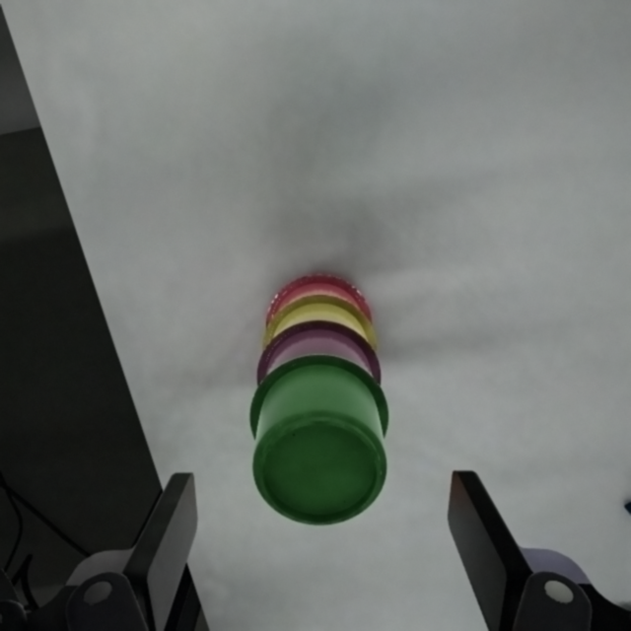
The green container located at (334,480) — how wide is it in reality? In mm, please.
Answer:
41 mm
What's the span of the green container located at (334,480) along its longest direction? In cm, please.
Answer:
5.9 cm
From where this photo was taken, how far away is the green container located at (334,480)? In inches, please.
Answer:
5.7 in
